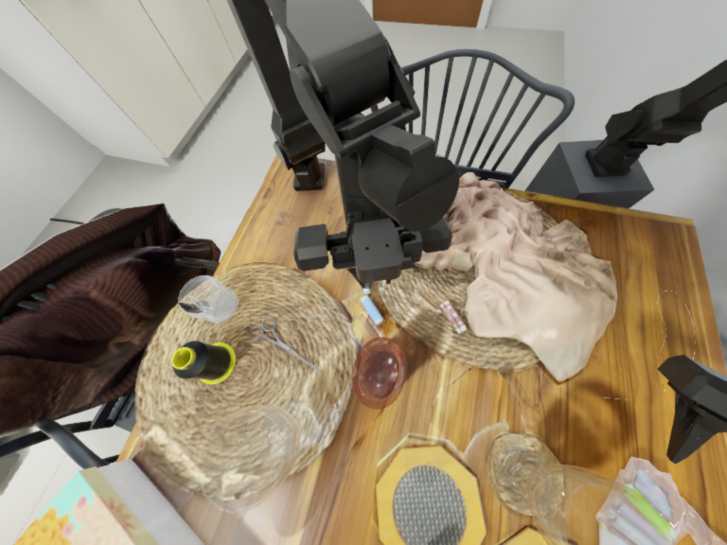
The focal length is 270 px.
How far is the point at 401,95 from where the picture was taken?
0.22m

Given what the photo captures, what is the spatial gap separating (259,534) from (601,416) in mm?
498

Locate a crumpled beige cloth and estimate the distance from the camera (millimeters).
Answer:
(565, 306), 390 millimeters

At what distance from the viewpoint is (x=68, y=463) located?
107.4cm

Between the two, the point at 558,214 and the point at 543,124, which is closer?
the point at 558,214

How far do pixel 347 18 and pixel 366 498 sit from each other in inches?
20.36

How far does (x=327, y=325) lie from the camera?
1.502ft

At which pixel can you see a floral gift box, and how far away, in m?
(148, 515), 0.342 m

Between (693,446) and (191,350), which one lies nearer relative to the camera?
(693,446)

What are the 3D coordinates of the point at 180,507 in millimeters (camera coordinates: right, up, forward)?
(-255, -327, 375)

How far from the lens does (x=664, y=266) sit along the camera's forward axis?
0.46 meters

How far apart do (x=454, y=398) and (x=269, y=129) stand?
192.9 centimetres

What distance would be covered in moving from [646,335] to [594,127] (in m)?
1.34

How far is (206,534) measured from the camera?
14.22 inches

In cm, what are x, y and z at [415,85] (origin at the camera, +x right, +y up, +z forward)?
(35.3, 128.1, 184.6)

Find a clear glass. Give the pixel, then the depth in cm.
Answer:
(238,458), 30.3 cm

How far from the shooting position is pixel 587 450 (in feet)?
1.21

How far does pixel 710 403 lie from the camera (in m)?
0.24

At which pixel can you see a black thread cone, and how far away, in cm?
(191,363), 37.0 cm

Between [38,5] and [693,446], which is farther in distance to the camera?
[38,5]

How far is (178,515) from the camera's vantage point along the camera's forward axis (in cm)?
36.9

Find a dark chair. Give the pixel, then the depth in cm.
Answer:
[569, 102], 60.6 cm
